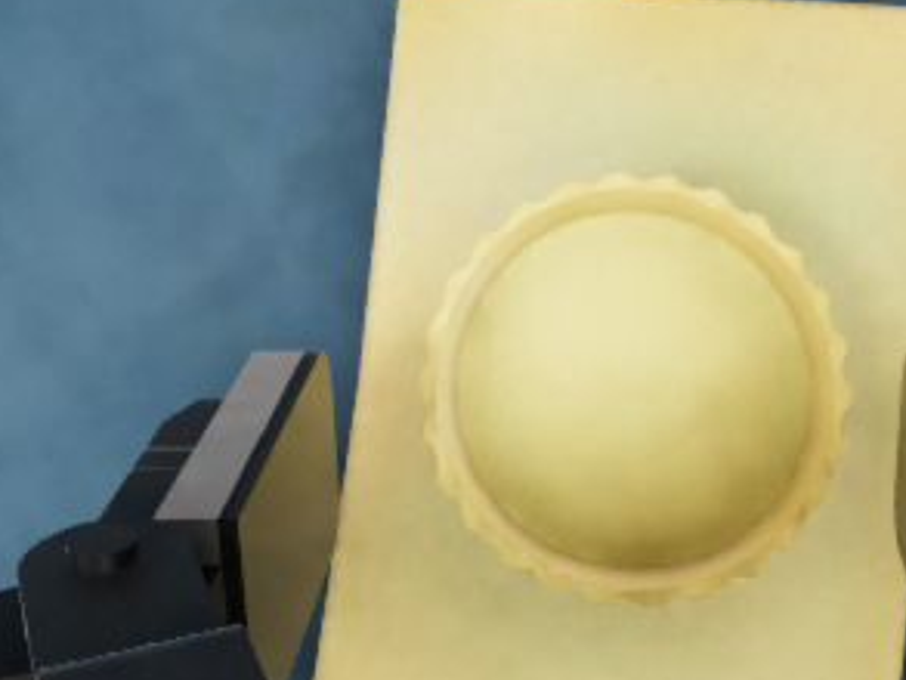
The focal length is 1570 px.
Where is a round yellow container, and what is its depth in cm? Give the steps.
Pixel: (610, 375)
Endpoints: (418, 377), (850, 404)
Span in the image = √((850 - 418)² + (404 - 377)²) = 433 px
Real span ≈ 4.7 cm
Distance from the camera = focal length · real span / span in the image = 1570 · 4.7 / 433 = 17.0 cm
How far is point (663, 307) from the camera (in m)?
0.183
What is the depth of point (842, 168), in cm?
18.6
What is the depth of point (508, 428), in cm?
18.2
